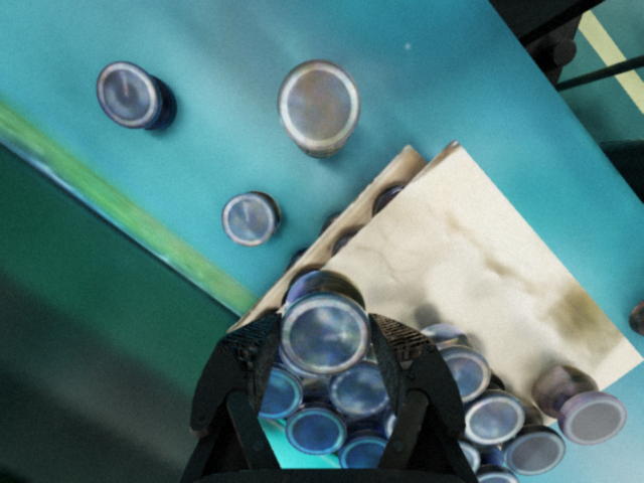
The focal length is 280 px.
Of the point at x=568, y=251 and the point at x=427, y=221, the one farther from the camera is the point at x=568, y=251.
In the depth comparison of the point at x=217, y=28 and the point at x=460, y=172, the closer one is the point at x=460, y=172.
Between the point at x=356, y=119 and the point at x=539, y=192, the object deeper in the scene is the point at x=539, y=192.
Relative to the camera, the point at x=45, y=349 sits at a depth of 0.419m.
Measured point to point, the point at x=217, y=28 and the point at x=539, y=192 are 0.421m apart.
